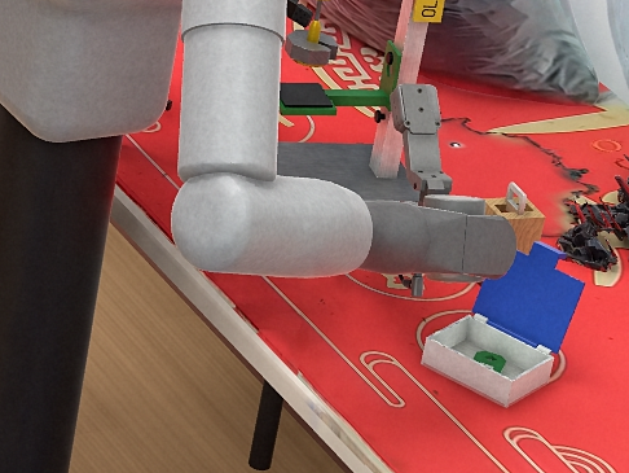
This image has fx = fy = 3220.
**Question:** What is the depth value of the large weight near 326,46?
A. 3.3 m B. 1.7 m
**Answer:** A. 3.3 m

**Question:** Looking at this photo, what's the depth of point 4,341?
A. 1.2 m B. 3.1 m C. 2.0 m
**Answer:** B. 3.1 m

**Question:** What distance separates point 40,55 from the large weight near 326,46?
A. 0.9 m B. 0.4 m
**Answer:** B. 0.4 m

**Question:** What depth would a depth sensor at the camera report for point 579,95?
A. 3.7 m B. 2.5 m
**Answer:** A. 3.7 m

